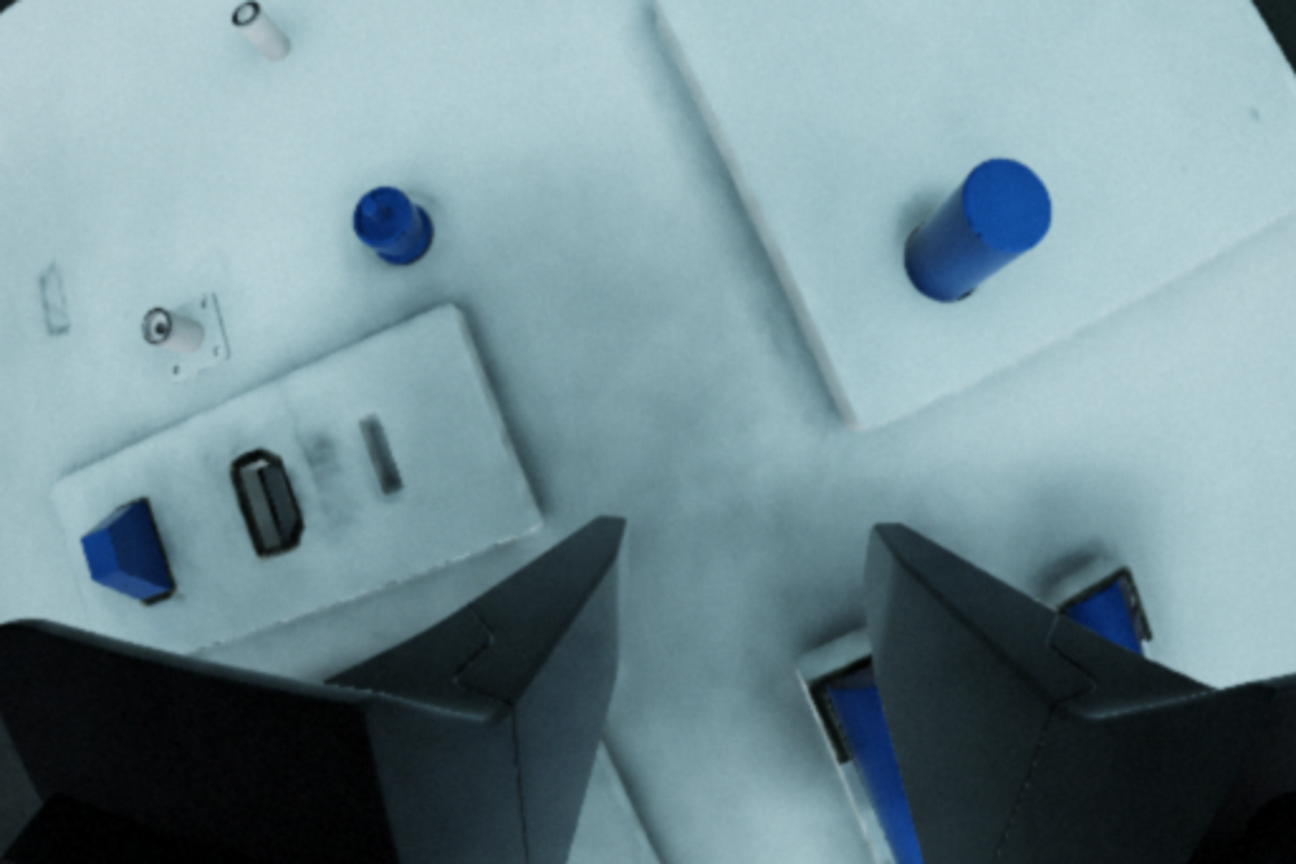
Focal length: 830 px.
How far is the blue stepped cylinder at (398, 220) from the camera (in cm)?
17.4
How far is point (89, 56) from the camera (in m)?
0.200
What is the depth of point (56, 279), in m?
0.187
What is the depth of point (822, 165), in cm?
16.4
